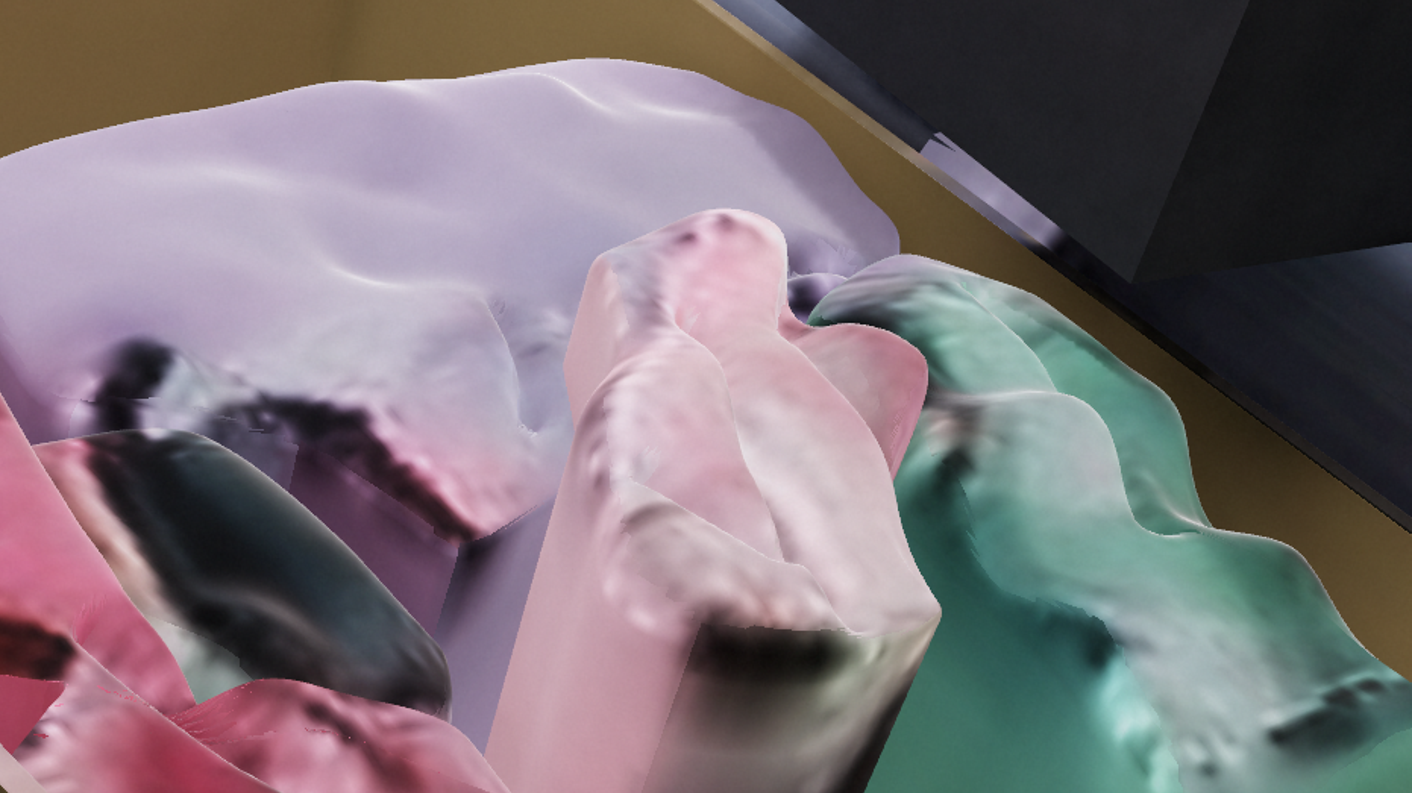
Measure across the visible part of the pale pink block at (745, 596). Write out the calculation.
Physical span: about 6.8 cm
Endpoints: (540, 555), (934, 634)
Span in the image = sqrt((934 - 540)^2 + (634 - 555)^2) = 402 px
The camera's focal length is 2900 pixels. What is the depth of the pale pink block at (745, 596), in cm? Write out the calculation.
Depth = focal length * physical span / span in the image = 2900 * 6.8 / 402 = 49.1 cm
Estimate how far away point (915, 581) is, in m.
0.458
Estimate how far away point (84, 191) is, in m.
0.545
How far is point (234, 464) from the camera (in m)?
0.491
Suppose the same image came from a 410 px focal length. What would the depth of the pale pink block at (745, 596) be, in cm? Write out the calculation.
Depth = focal length * physical span / span in the image = 410 * 6.8 / 402 = 6.9 cm
